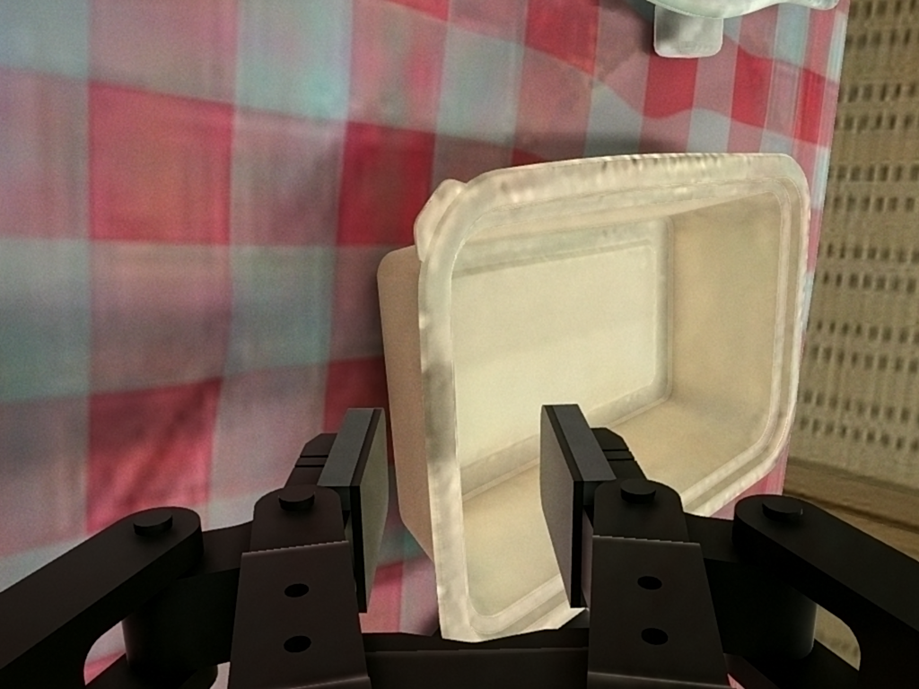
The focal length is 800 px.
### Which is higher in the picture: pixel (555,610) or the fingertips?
the fingertips

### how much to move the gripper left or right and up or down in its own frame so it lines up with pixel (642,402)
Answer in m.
right 0.073 and down 0.043

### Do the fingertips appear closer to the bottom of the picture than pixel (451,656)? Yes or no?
no

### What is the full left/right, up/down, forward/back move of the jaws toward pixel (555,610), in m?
right 0.026, down 0.065 and forward 0.048

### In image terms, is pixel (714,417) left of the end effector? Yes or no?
no

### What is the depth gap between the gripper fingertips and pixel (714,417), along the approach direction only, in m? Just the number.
0.150

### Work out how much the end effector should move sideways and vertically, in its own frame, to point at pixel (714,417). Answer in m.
right 0.101 and down 0.049

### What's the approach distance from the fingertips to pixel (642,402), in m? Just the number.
0.153

